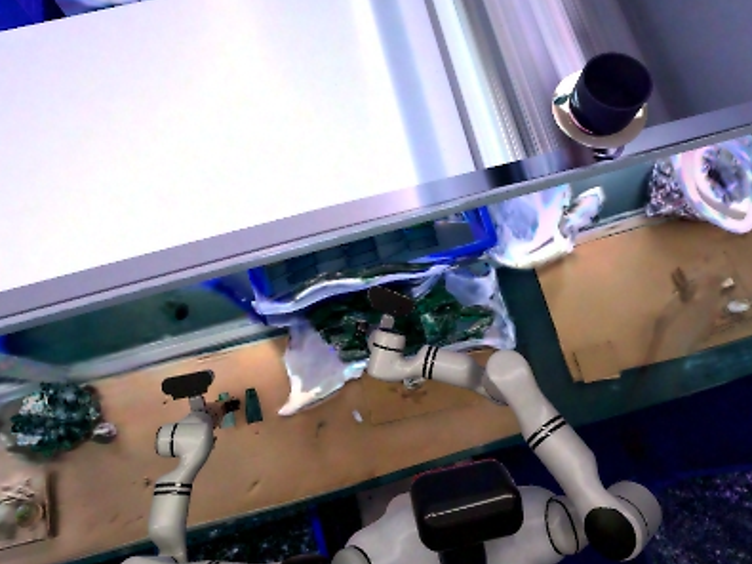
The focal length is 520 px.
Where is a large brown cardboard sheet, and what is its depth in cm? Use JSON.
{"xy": [682, 296], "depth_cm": 133.2}
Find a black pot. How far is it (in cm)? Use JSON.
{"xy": [593, 107], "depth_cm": 84.5}
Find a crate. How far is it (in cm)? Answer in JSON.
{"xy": [726, 559], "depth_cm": 182.4}
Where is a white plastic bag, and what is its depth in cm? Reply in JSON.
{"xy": [297, 303], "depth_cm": 119.1}
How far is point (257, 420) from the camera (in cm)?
123.3
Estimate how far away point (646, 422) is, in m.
1.998
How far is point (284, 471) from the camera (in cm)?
120.2
